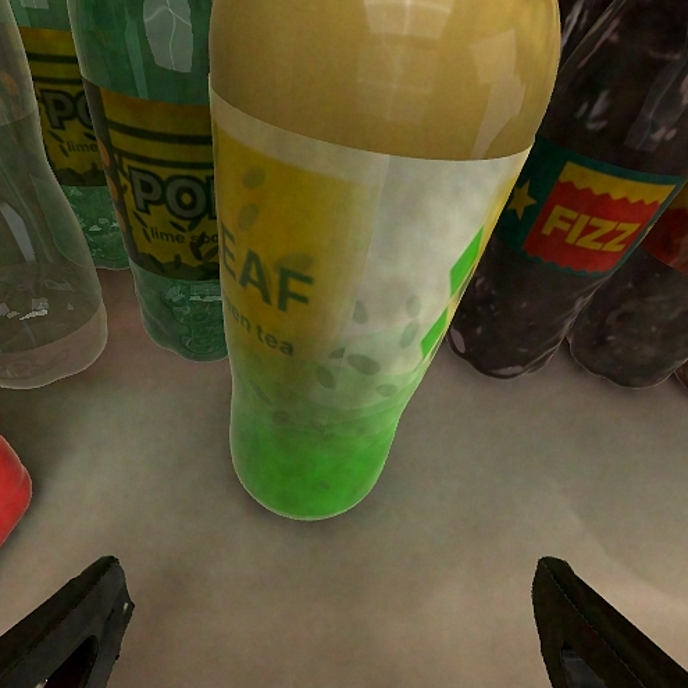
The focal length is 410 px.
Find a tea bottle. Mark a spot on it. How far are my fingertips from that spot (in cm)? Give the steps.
Where the fingertips would meet: at (324, 575), depth: about 9.1 cm
Tea bottle: at (373, 114), depth: about 5.8 cm
Ahead = object depth - fingertip depth = 5.8 - 9.1 = -3.3 cm
Right of the fingertips: about 0.7 cm
Down from the fingertips: about -8.4 cm
Distance = sqrt(ahead^2 + right^2 + down^2) = sqrt((-3.3)^2 + 0.7^2 + (-8.4)^2) = 9.1 cm
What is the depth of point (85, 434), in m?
0.180
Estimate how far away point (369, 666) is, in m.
0.135
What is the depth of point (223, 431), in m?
0.190
